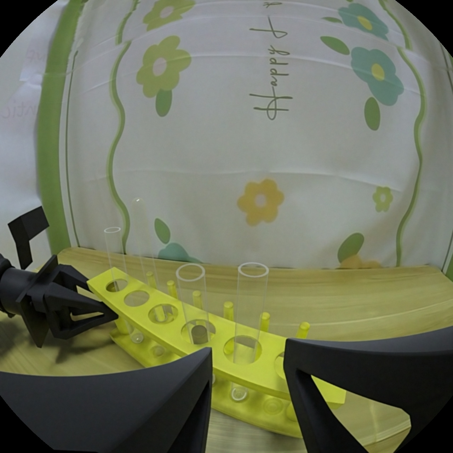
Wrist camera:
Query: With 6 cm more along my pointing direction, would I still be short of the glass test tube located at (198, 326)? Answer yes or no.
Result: No
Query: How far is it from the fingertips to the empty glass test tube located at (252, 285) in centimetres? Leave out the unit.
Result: 3.2
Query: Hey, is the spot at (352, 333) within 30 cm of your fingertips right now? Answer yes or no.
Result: Yes
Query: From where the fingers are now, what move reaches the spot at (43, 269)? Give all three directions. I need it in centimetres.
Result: 21.5 to the left, 1.1 up, 8.2 forward
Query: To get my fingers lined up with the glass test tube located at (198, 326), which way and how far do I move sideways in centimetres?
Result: 2.4 to the left
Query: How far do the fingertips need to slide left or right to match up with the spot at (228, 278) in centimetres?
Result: 0.5 to the left
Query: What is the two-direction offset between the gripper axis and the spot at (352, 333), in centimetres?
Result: 15.3 to the right, 7.3 down
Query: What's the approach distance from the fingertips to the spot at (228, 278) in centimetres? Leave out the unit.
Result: 27.0
